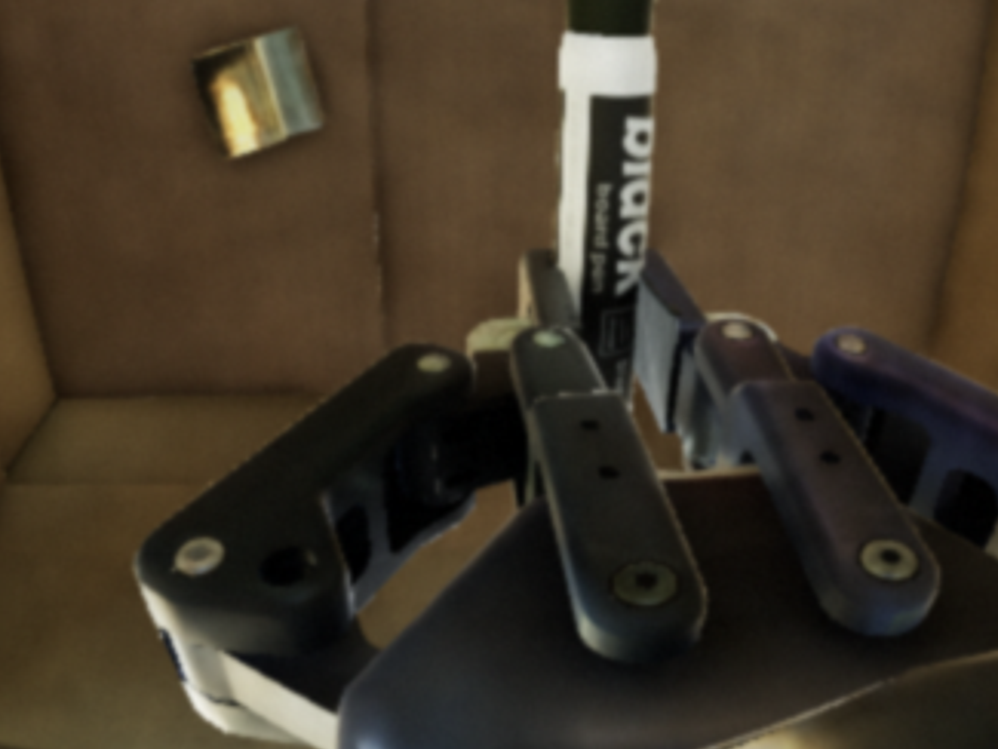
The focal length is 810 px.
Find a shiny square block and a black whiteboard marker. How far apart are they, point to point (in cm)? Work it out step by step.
Shiny square block: pixel (271, 69), depth: about 31.3 cm
Black whiteboard marker: pixel (594, 118), depth: about 13.5 cm
Offset across the image: about 11.9 cm
Depth offset = 31.3 - 13.5 = 17.8 cm
Distance = sqrt(offset across the image^2 + depth offset^2) = sqrt(11.9^2 + 17.8^2) = 21.4 cm
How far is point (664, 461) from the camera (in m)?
0.330
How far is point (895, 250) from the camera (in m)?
0.348
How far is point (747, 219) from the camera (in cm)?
34.3
